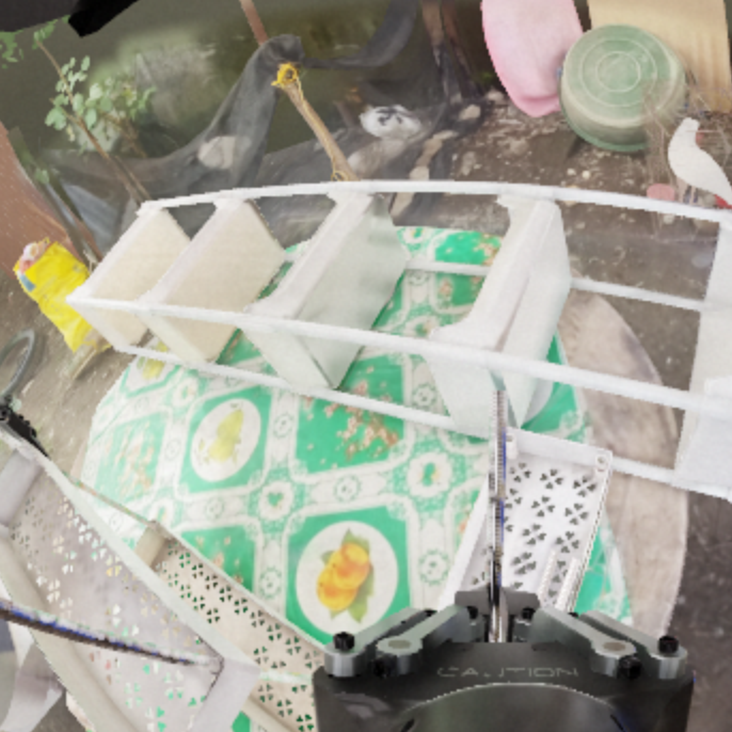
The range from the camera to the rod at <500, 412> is 212 millimetres.
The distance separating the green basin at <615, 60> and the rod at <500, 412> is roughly 1615 millimetres.
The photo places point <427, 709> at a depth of 77 millimetres.
